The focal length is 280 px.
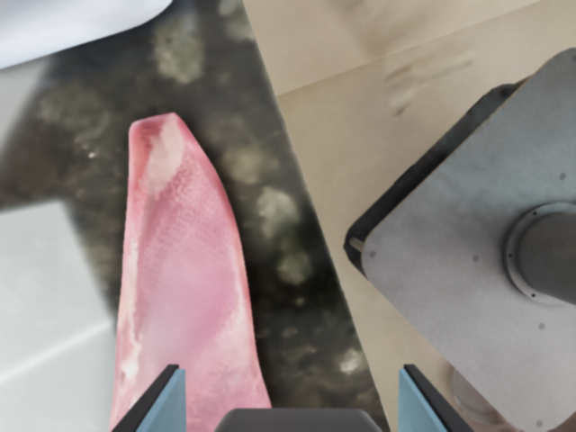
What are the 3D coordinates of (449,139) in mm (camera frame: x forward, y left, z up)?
(671, -391, 184)

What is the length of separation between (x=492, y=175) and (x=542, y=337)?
0.328m

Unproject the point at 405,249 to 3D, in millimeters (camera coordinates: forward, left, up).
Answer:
(526, -223, -64)

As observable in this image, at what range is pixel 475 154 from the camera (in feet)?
1.688

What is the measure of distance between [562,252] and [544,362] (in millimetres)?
264

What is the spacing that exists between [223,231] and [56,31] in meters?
0.107

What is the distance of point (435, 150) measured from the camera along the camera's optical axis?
0.673 m

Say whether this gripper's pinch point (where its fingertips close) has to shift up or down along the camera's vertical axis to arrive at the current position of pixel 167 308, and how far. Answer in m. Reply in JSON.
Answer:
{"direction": "up", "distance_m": 0.031}

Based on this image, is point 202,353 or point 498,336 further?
point 498,336

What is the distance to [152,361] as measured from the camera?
0.128 metres

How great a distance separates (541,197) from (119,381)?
2.251 feet

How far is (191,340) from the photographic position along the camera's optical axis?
0.417 ft

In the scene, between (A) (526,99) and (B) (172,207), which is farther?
(A) (526,99)

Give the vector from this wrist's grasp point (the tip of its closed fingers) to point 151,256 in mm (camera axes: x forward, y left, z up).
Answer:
(16, 63, 55)

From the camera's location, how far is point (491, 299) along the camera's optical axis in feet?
1.741

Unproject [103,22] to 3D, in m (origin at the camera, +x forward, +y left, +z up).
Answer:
(0.116, 0.077, 0.081)

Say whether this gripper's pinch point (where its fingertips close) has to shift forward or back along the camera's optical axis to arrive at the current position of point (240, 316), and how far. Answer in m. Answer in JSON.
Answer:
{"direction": "forward", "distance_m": 0.019}

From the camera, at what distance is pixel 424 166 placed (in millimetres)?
675

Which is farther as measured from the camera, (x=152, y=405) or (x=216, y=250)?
(x=216, y=250)

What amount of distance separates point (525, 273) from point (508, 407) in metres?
0.275

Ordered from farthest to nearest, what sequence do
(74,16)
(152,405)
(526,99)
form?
(526,99)
(74,16)
(152,405)

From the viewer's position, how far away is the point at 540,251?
18.29 inches

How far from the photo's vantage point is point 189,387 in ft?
0.423

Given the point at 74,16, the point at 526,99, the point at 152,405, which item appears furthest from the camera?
the point at 526,99

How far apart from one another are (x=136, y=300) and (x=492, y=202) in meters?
0.603

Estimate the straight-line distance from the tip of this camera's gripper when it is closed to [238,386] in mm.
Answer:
31

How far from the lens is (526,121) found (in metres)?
0.511
